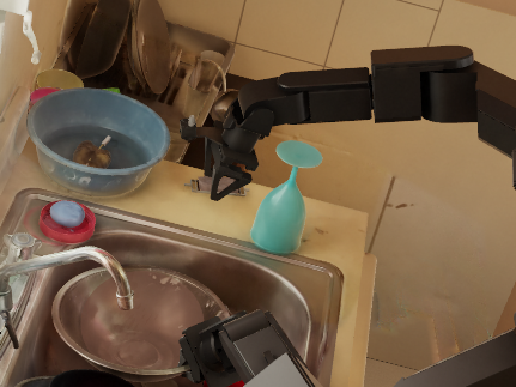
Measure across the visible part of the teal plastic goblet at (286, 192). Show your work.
True span ~ 18.9 cm
Edge pixels: (271, 251), (300, 141)
Apparent span = sqrt((300 - 271)**2 + (251 - 141)**2) = 114 px
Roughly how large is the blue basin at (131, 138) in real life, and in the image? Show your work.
True span ~ 22.9 cm
Edge pixels: (33, 141), (169, 141)
Apparent span = 169 - 33 = 136 px
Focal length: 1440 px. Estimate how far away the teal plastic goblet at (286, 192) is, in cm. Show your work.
Distance from the camera = focal length * true span / apparent span = 1440 * 18.9 / 114 = 238.7 cm
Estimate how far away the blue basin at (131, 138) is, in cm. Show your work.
Distance from the camera = focal length * true span / apparent span = 1440 * 22.9 / 136 = 242.5 cm
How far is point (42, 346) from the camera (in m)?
2.271
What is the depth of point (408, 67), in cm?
229.7
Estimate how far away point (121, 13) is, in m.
2.870
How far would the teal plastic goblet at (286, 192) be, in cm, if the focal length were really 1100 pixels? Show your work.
Distance from the camera = focal length * true span / apparent span = 1100 * 18.9 / 114 = 182.4 cm
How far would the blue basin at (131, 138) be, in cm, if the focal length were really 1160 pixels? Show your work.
Distance from the camera = focal length * true span / apparent span = 1160 * 22.9 / 136 = 195.3 cm
